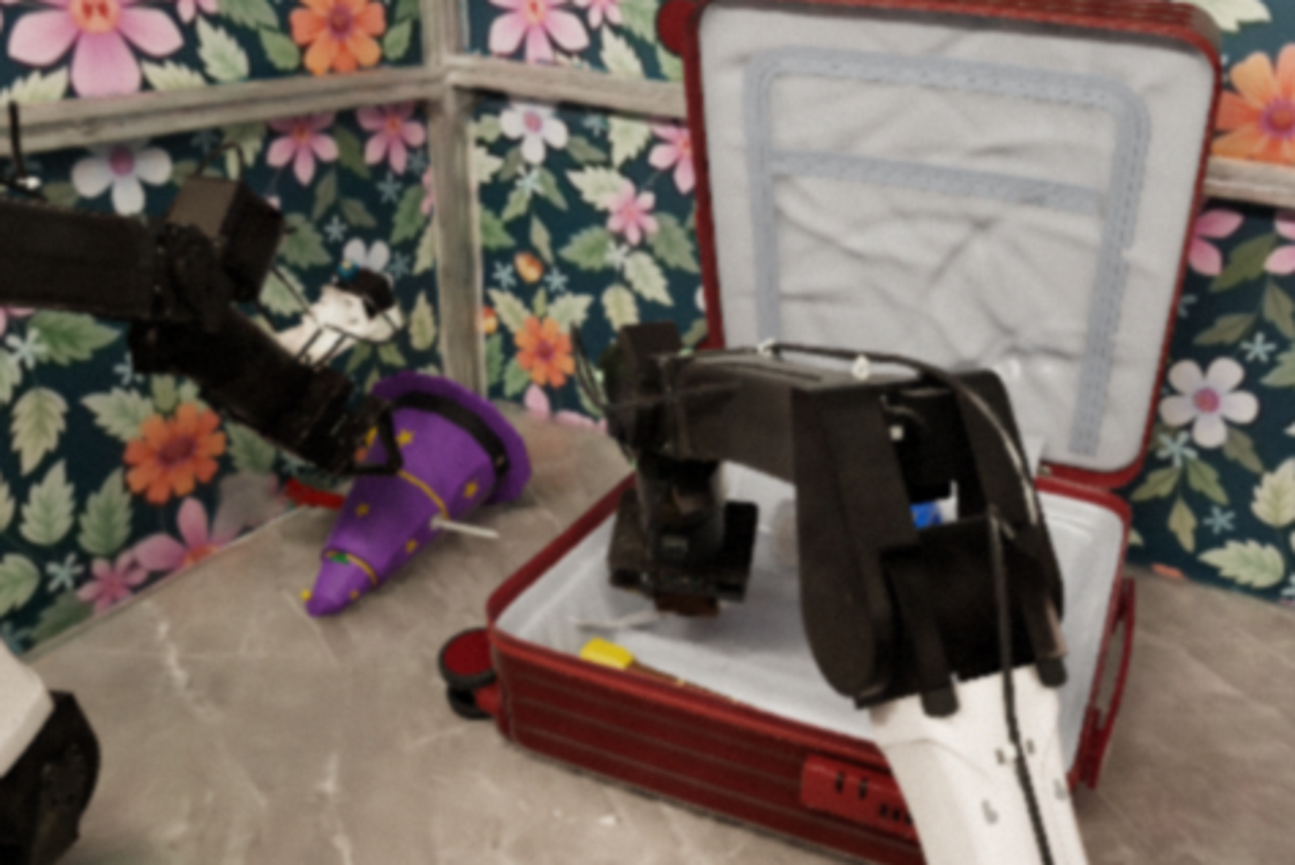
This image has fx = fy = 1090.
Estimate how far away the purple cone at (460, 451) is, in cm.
106.7
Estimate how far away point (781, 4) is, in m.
0.840
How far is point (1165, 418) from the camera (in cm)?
106.2
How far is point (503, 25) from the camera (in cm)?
117.4
